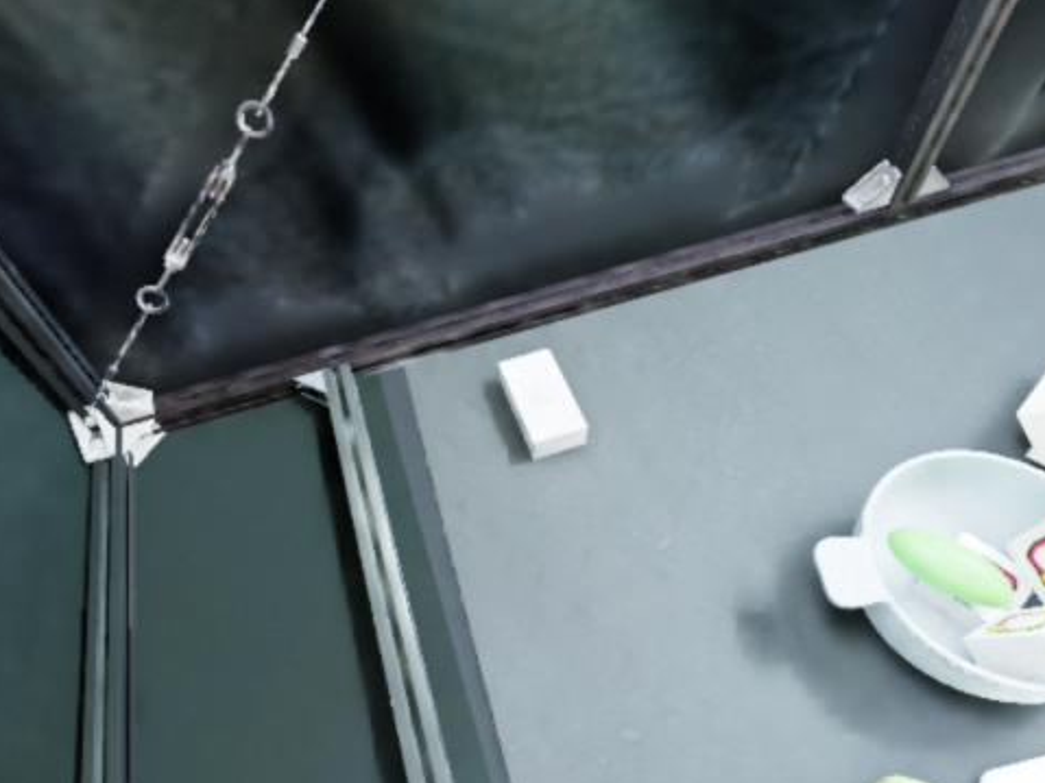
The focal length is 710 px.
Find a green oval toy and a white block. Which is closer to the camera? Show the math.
Green oval toy: at (974, 574), depth ≈ 33.9 cm
White block: at (557, 408), depth ≈ 45.4 cm
Compare the depths: 33.9 < 45.4
Answer: green oval toy
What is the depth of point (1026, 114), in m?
0.519
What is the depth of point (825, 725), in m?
0.351
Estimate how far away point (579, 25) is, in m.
0.378
